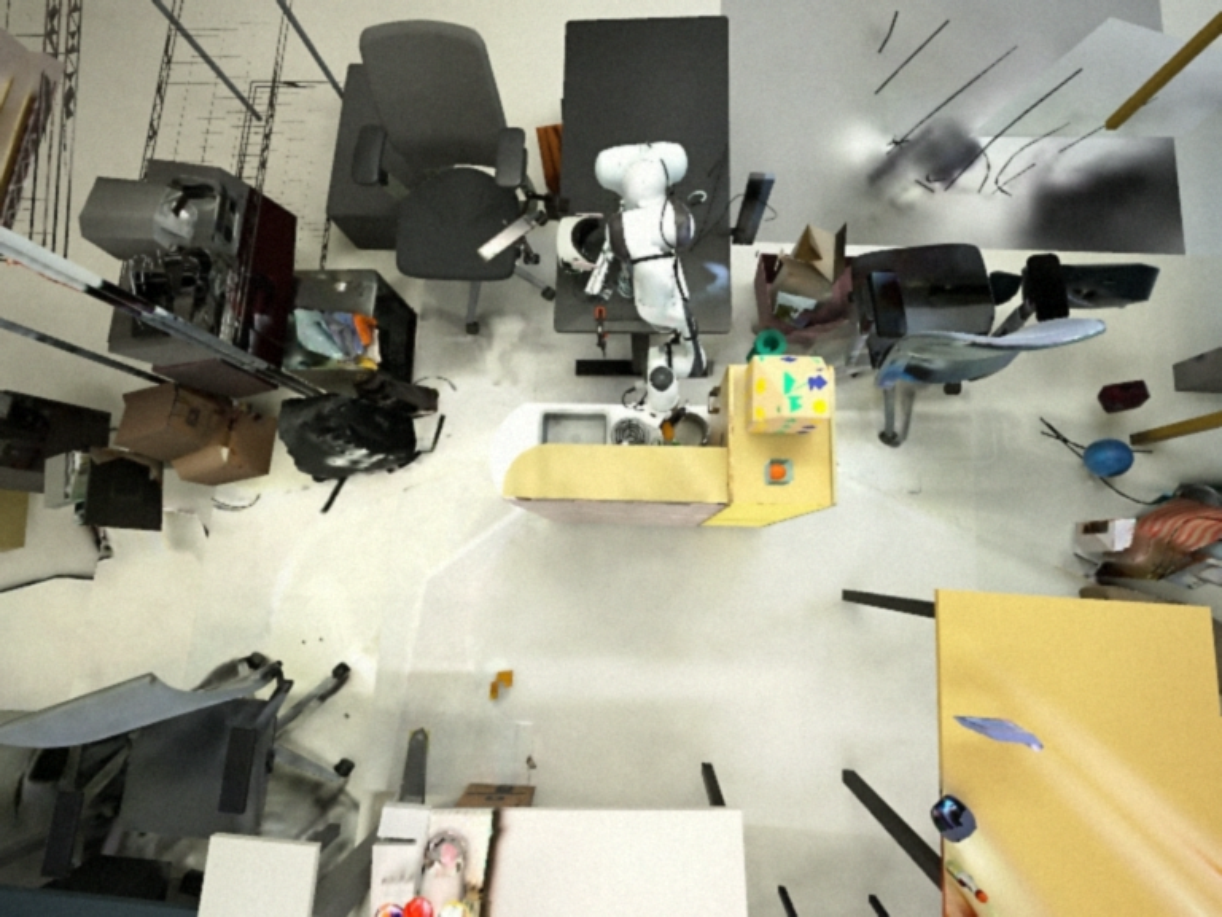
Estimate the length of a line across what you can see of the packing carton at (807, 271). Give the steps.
Actual size ≈ 26.6 cm
Opposite edges: (807, 224), (807, 298)
Apparent size = 298 − 224 = 74 px
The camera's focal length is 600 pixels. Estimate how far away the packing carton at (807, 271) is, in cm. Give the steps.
Depth = focal length × actual size / apparent size = 600 × 26.6 / 74 = 215.7 cm
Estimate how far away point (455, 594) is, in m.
2.605
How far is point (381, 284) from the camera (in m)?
2.481
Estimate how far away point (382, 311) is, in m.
2.604
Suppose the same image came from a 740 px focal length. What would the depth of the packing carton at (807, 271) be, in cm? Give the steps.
Depth = focal length × actual size / apparent size = 740 × 26.6 / 74 = 266.0 cm
